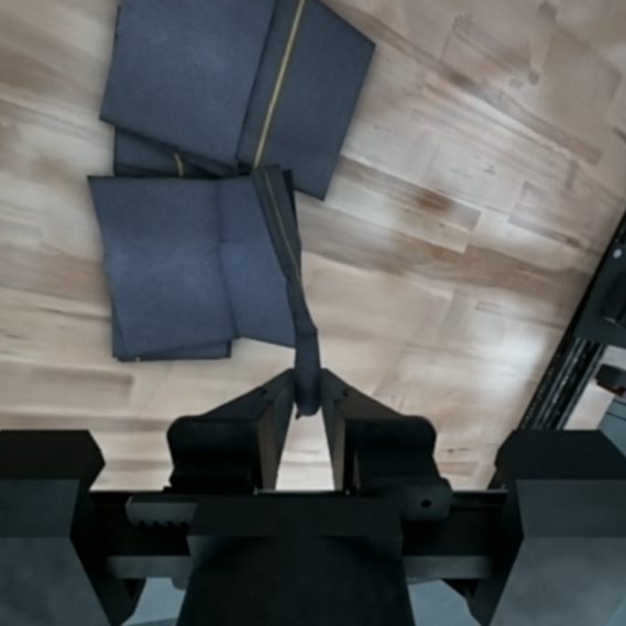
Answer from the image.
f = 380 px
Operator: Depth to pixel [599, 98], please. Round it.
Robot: The camera is 40 cm from pixel [599, 98].
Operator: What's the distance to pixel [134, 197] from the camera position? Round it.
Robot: 27 cm, roughly.
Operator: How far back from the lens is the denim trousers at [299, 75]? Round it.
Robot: 28 cm from the camera.
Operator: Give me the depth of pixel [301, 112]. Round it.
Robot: Somewhere near 29 cm.
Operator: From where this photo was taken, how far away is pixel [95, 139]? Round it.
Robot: Maybe 26 cm.
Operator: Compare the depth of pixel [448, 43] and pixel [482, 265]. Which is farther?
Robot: The farther one is pixel [482, 265].
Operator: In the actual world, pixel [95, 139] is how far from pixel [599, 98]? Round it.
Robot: About 48 cm, straight-line.
